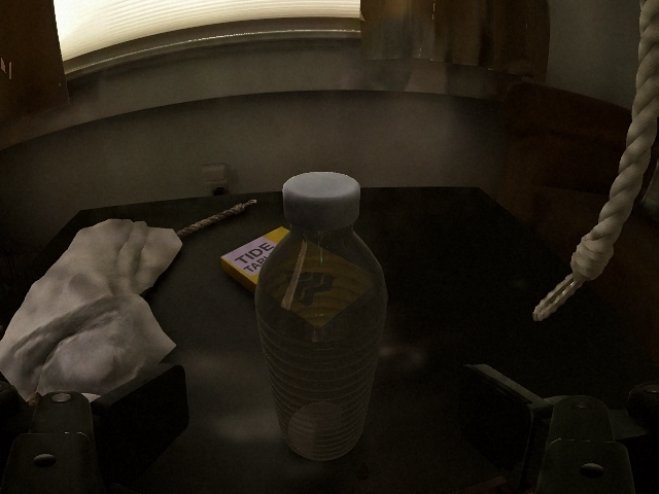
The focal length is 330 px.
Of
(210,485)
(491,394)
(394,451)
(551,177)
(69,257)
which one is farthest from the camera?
(551,177)

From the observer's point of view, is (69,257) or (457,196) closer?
(69,257)

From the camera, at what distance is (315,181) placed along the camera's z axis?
0.125 meters

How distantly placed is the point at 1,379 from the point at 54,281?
297 millimetres

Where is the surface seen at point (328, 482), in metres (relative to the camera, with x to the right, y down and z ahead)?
(0.000, 0.170, 0.194)

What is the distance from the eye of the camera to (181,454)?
0.666 feet

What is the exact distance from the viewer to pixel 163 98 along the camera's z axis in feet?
2.518

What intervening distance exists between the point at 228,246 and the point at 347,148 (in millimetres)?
639

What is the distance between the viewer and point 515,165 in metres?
0.789

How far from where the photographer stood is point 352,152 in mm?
992

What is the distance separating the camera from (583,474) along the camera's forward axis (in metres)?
0.021

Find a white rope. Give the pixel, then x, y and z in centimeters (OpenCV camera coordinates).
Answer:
[589, 255], at (10.7, 0.4, 10.5)

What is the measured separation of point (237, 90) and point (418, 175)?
0.643m

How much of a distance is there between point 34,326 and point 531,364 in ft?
1.725

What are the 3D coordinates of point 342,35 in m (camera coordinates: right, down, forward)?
(0.033, -0.547, 0.722)

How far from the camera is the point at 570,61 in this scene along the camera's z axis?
87.0cm

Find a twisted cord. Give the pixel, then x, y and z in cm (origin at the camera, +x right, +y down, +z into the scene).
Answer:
[236, 211], at (-15.8, -6.0, 53.6)

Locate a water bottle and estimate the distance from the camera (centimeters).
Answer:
[344,284], 12.5 centimeters

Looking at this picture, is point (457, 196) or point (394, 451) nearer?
point (394, 451)

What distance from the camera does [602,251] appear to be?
100 millimetres
